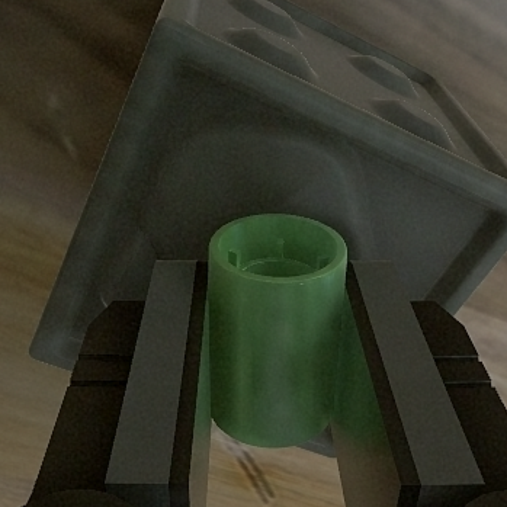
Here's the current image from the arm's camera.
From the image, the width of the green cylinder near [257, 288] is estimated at 1.5 cm.
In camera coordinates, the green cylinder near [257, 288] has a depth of 7.0 cm.
